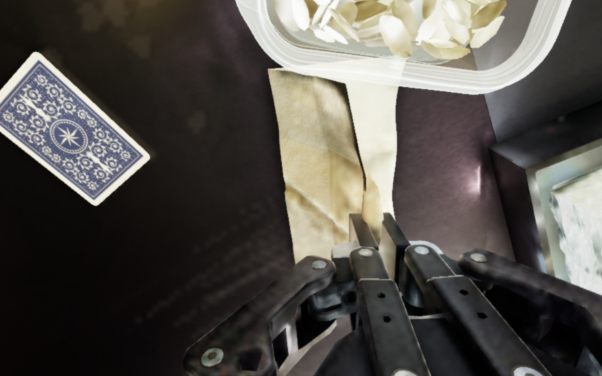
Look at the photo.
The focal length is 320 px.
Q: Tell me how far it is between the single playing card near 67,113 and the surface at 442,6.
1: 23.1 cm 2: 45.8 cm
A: 1
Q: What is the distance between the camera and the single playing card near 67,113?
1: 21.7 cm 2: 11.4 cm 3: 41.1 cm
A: 1
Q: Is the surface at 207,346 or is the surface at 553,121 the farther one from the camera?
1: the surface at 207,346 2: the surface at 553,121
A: 2
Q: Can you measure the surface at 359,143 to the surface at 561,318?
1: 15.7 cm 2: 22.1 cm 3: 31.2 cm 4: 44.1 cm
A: 1
